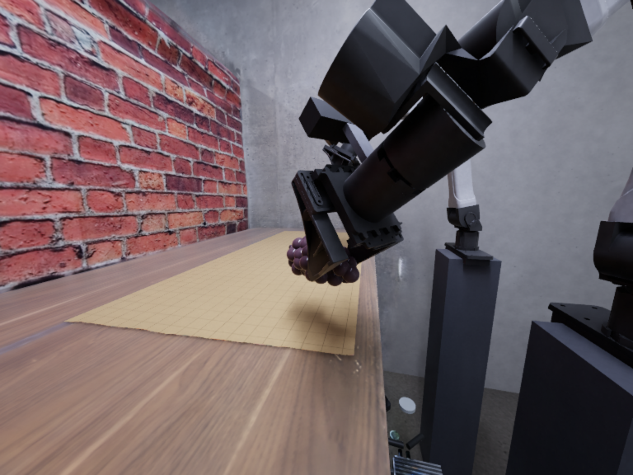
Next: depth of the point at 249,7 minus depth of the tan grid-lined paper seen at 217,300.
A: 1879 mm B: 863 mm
B
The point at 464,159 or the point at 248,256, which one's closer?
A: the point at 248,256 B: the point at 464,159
B
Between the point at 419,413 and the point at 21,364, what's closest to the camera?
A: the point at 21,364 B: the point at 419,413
A
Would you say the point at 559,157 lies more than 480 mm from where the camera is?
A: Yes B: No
A
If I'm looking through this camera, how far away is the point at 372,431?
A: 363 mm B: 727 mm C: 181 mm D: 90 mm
C
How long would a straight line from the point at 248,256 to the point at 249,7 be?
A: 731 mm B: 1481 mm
B
